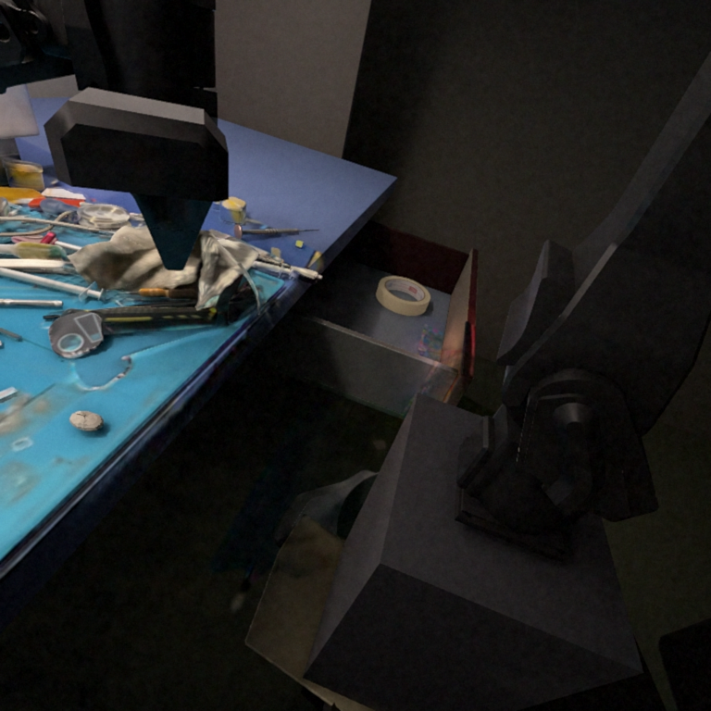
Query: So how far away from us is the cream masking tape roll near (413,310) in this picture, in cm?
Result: 69
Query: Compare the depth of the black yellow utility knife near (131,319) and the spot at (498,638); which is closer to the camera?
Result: spot at (498,638)
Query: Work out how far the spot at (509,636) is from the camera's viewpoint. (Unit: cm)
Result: 20
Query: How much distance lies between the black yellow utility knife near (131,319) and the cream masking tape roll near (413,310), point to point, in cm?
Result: 50
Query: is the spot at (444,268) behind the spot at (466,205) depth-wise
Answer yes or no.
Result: no
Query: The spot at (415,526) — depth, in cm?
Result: 21
